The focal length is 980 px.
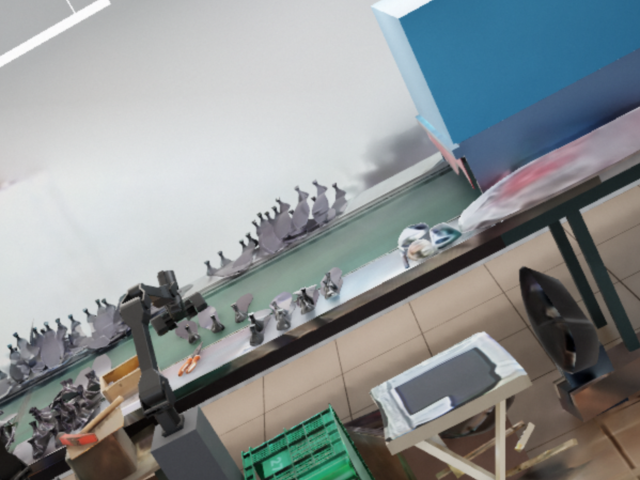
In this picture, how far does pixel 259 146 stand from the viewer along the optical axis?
14.709ft

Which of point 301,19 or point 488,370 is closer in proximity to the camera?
point 488,370

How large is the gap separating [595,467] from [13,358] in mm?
2218

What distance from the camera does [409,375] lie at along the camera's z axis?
2.668m

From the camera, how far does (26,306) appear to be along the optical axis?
463.4 cm

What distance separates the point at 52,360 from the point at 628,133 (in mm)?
2224

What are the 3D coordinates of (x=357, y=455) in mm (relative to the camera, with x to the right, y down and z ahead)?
(111, 642, 2891)

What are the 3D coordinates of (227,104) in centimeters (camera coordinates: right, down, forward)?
(-42.0, -61.3, 441.6)

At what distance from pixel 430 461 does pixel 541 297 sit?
603 millimetres

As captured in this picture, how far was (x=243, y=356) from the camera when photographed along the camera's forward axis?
287.4 centimetres

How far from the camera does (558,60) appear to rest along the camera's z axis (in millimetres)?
2893

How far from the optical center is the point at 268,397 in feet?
15.015

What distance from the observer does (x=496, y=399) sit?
241.5 centimetres

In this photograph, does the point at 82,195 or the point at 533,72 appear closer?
the point at 533,72

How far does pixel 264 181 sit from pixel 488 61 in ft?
6.013

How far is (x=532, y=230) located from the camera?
3037mm

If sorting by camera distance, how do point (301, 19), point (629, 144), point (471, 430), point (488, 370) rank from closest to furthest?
point (488, 370) → point (629, 144) → point (471, 430) → point (301, 19)
